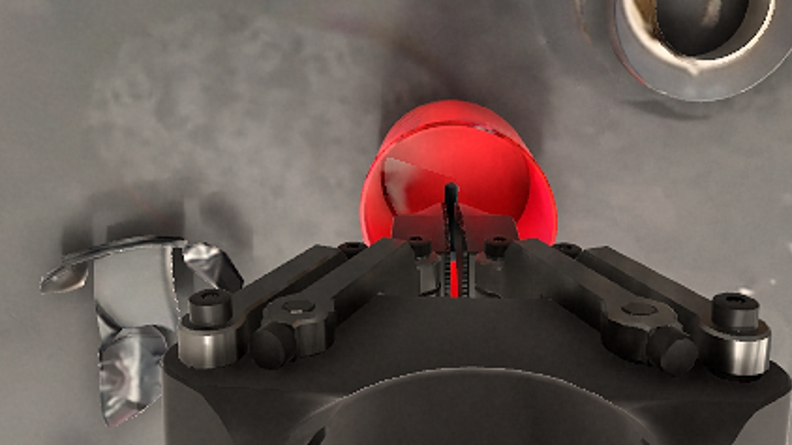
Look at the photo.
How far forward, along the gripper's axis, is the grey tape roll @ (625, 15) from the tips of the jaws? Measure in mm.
~23 mm
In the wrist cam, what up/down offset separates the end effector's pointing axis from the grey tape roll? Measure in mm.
Up 55 mm
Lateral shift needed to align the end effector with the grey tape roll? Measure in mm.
Right 53 mm
